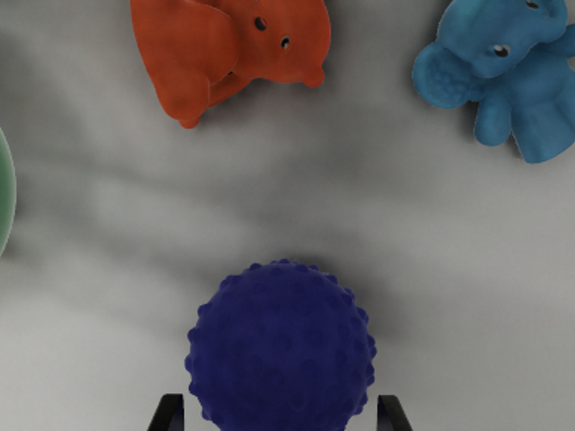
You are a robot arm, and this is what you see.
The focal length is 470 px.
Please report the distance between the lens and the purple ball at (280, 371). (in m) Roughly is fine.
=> 0.18 m
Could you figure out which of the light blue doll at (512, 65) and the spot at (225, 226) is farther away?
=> the spot at (225, 226)
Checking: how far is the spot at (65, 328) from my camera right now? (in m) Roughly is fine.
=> 0.26 m
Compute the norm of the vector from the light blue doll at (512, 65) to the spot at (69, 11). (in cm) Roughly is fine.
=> 21 cm
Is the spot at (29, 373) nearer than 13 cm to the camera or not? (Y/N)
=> N
